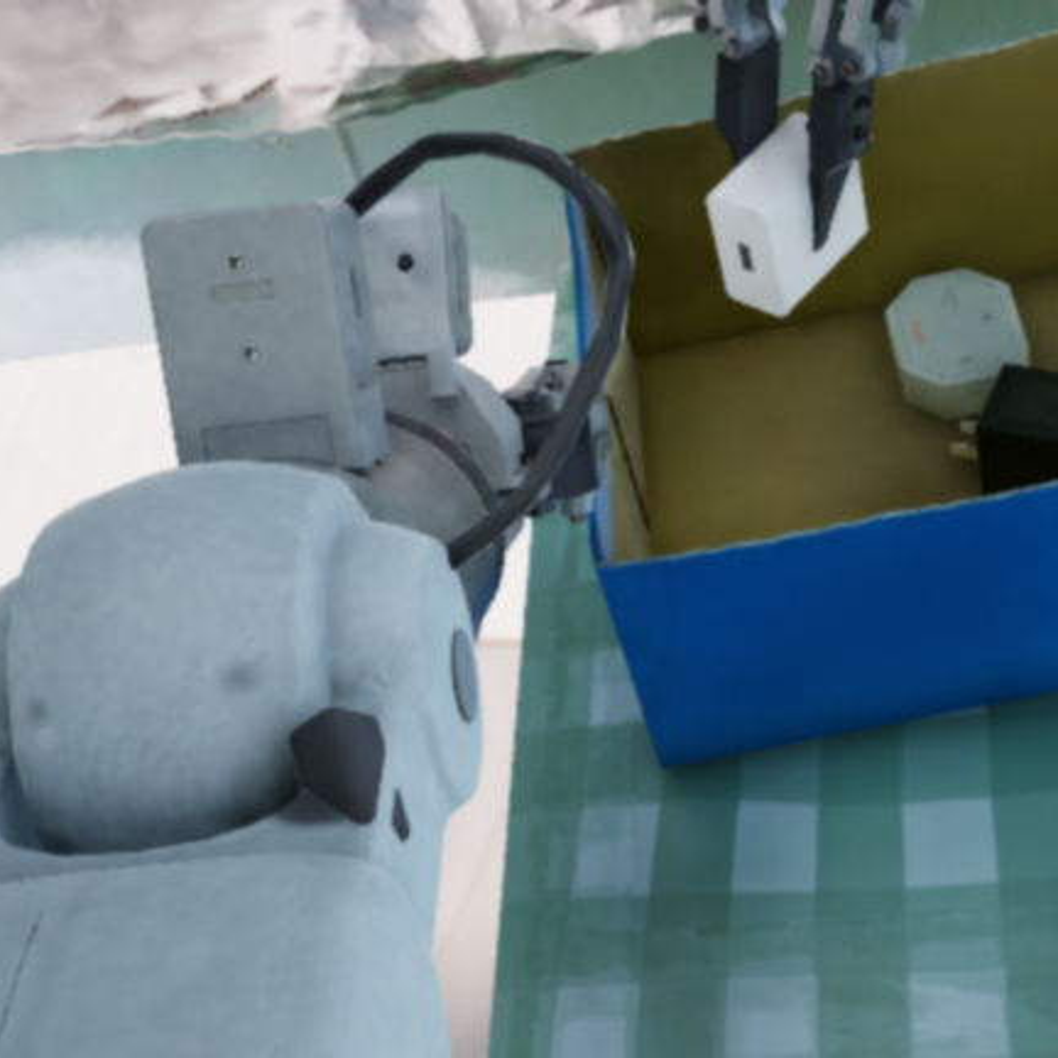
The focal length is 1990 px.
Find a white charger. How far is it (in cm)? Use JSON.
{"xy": [750, 248], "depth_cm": 67.5}
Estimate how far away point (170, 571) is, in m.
0.362
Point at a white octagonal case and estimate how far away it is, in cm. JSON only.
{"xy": [946, 363], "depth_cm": 81.7}
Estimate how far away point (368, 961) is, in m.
0.303
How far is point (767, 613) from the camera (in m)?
0.676
